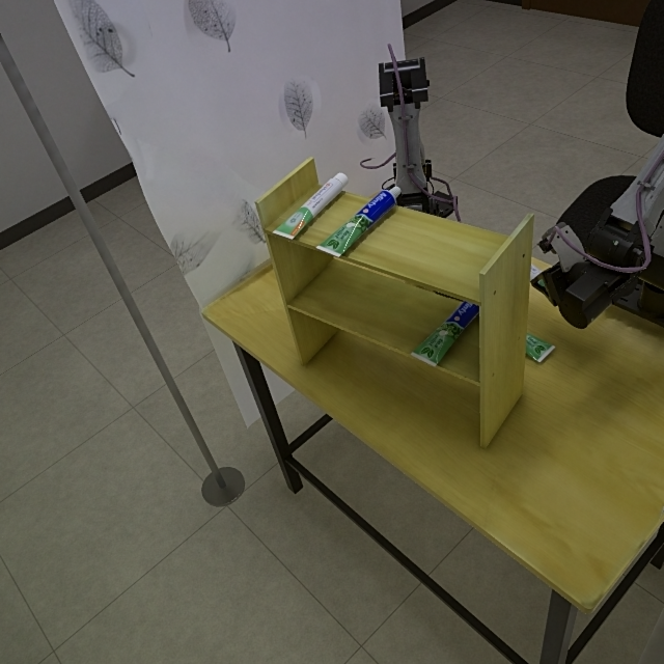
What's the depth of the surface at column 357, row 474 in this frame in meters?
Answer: 2.04
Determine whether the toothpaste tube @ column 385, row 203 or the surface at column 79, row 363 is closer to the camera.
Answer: toothpaste tube @ column 385, row 203
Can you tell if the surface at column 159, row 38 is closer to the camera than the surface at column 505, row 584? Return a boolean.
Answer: true
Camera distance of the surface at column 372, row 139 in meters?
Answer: 1.70
